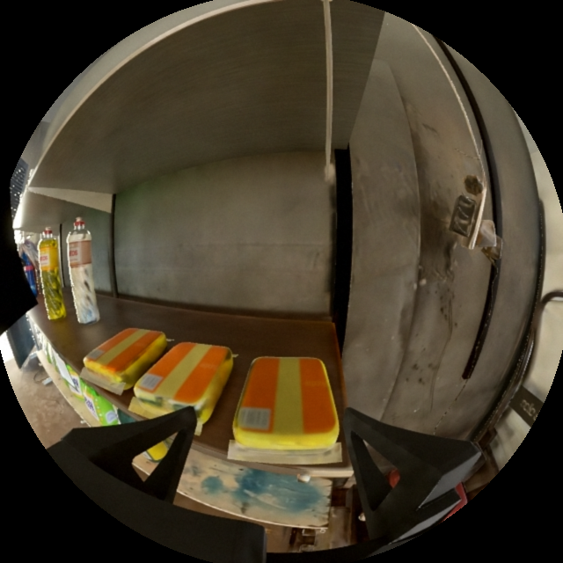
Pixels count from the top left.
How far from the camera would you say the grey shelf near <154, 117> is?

Approximately 16.8 centimetres.

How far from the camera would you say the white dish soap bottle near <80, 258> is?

Approximately 26.3 centimetres.

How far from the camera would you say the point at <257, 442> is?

Approximately 10.8 centimetres.

